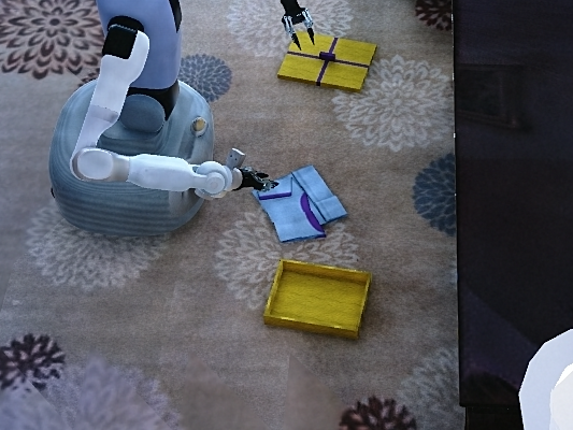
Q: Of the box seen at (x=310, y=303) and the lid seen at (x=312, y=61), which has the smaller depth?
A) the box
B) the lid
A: A) the box
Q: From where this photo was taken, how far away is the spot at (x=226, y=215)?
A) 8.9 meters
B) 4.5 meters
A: B) 4.5 meters
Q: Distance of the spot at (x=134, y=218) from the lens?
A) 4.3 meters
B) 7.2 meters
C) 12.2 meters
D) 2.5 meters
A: A) 4.3 meters
